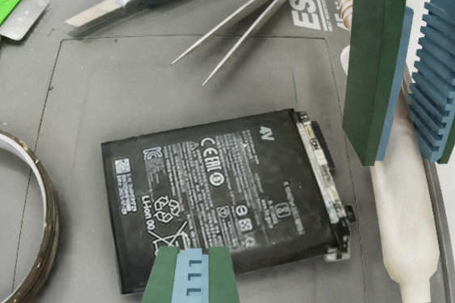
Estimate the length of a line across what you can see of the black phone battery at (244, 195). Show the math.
Physical size ≈ 8.9 cm
Opposite edges: (108, 217), (333, 181)
Apparent size = √((333 − 108)² + (217 − 181)²) = 228 px
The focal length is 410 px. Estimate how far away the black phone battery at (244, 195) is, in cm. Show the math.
Distance from the camera = focal length × physical size ÷ apparent size = 410 × 8.9 ÷ 228 = 16.0 cm
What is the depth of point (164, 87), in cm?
18.5
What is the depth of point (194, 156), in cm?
16.1
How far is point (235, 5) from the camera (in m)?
0.210
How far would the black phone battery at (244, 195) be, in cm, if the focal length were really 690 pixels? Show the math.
Distance from the camera = focal length × physical size ÷ apparent size = 690 × 8.9 ÷ 228 = 26.9 cm
